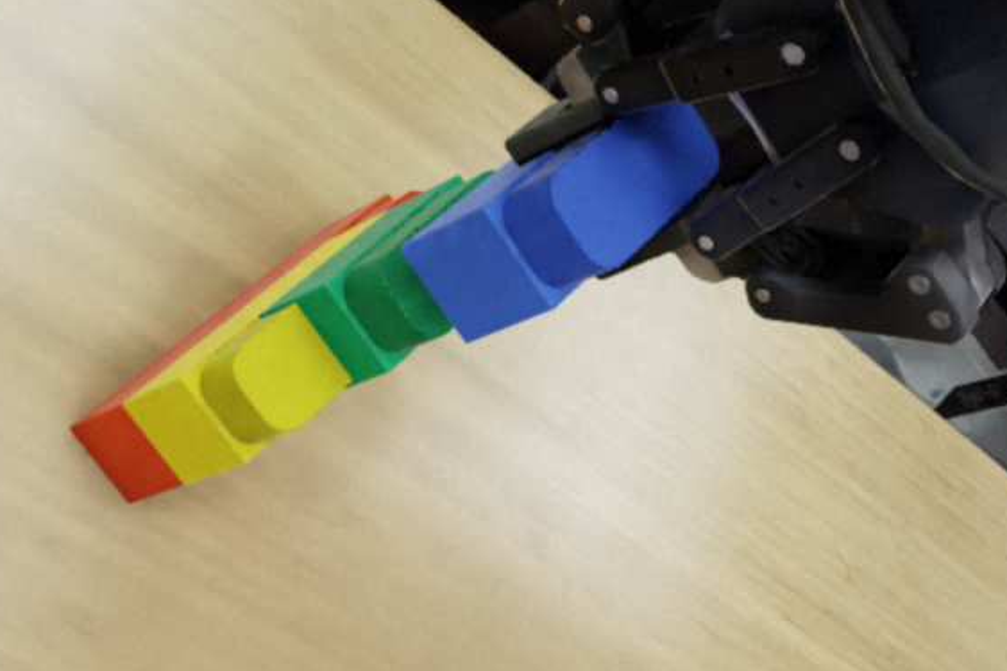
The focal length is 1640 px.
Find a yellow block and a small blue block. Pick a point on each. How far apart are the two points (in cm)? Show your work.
Yellow block: at (251, 387), depth: about 45.2 cm
Small blue block: at (480, 253), depth: about 40.8 cm
Offset in the image plane: about 7.8 cm
Depth offset = 45.2 - 40.8 = 4.4 cm
Straight-line distance = sqrt(offset in the image plane^2 + depth offset^2) = sqrt(7.8^2 + 4.4^2) = 9.0 cm
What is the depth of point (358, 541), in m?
0.57
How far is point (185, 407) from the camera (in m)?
0.47
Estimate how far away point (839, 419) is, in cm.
76.3
